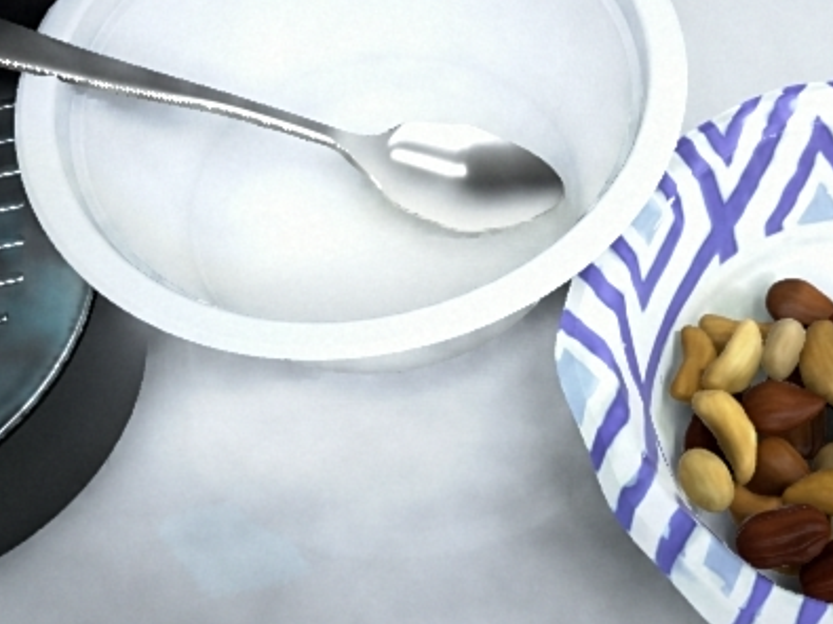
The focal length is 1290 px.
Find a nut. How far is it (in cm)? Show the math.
Location: (699, 469)
Endpoints: (706, 451), (706, 511)
Size in pixels = 511 − 451 = 60 px
Physical size ≈ 1.4 cm
Distance = focal length × physical size ÷ size in pixels = 1290 × 1.4 ÷ 60 = 30.1 cm
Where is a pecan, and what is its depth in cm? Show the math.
Location: (804, 536)
Endpoints: (736, 543), (830, 528)
Size in pixels = √((830 − 736)² + (543 − 528)²) = 95 px
Physical size ≈ 2.1 cm
Distance = focal length × physical size ÷ size in pixels = 1290 × 2.1 ÷ 95 = 28.5 cm
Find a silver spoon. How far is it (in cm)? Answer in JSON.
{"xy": [496, 178], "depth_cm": 34.8}
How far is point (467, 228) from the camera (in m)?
0.33
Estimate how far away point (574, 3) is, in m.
0.33
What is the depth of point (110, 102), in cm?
31.6
